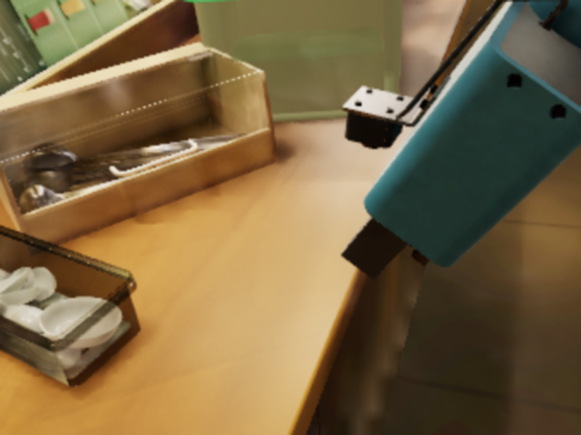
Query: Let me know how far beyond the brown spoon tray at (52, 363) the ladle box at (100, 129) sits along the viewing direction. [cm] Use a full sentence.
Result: Behind the brown spoon tray at (52, 363), at a greater camera distance, sits the ladle box at (100, 129), by 19.4 centimeters.
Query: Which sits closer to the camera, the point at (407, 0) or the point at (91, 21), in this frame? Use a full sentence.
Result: When the point at (407, 0) and the point at (91, 21) are compared by distance to the camera, the closer is the point at (91, 21).
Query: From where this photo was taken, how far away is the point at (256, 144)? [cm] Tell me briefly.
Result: The point at (256, 144) sits 89.5 centimeters from the camera.
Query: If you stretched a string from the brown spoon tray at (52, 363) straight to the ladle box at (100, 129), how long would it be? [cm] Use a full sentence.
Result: In the real scene, the brown spoon tray at (52, 363) and the ladle box at (100, 129) are separated by 31.1 centimeters, point to point.
